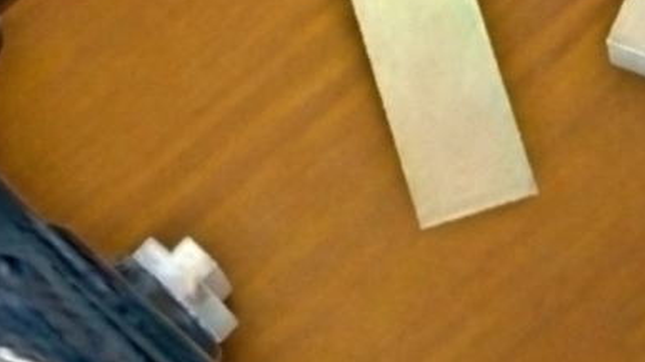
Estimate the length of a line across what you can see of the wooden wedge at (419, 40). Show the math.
Real size ≈ 3.0 cm
Endpoints: (369, 56), (483, 20)
Apparent size = √((483 − 369)² + (56 − 20)²) = 120 px
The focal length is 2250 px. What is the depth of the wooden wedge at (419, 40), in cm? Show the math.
Distance from the camera = focal length × real size ÷ apparent size = 2250 × 3.0 ÷ 120 = 56.2 cm
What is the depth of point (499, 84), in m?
0.558
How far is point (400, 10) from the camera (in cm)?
56.5
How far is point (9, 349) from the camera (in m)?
0.512
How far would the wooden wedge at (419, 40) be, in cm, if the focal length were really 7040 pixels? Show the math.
Distance from the camera = focal length × real size ÷ apparent size = 7040 × 3.0 ÷ 120 = 176.0 cm
